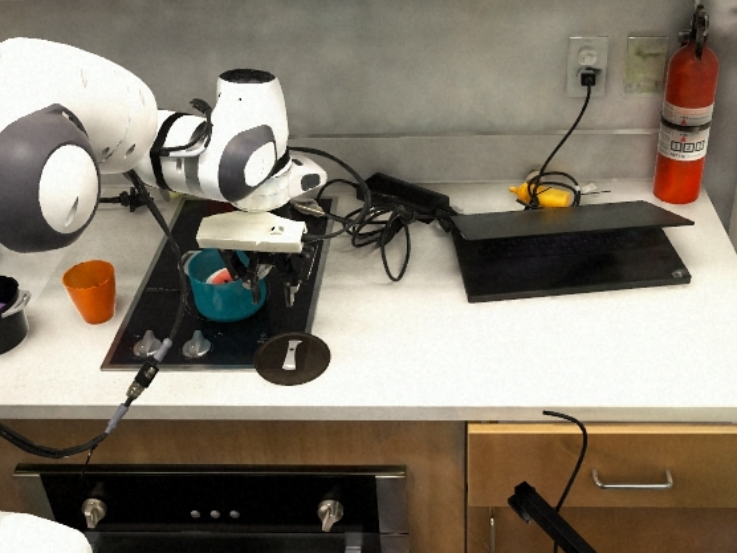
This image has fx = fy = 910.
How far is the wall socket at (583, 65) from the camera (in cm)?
162.8
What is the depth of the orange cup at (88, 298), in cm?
143.8
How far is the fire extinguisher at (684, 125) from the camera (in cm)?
164.4
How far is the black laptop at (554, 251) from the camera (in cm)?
152.7
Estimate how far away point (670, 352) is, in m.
1.323
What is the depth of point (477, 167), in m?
1.745
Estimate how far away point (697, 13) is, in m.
1.496
